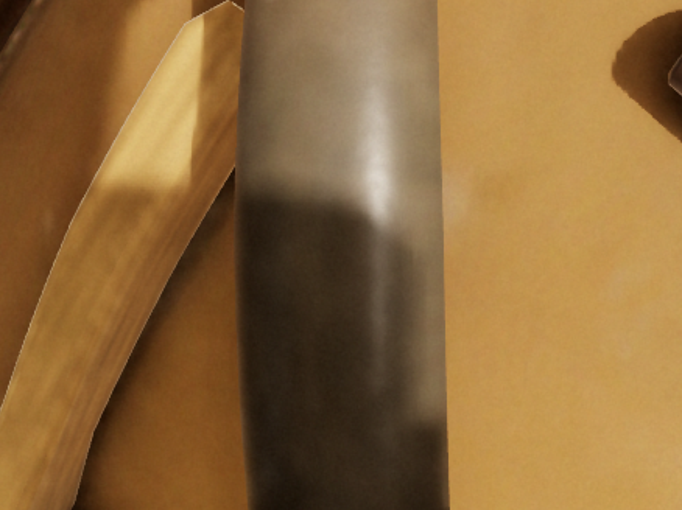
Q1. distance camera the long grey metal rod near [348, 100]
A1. around 56 millimeters

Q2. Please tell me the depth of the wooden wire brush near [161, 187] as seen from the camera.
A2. around 109 millimeters

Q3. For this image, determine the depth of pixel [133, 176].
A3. around 109 millimeters

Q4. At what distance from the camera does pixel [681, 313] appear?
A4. around 104 millimeters

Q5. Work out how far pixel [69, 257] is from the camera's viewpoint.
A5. around 114 millimeters

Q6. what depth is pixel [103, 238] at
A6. around 112 millimeters

